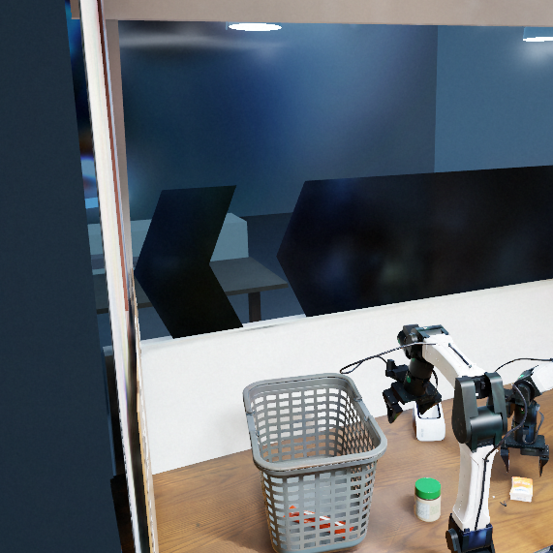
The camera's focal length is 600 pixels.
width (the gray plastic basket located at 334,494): 0.9 feet
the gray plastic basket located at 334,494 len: 1.5 feet
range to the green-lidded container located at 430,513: 4.9 feet
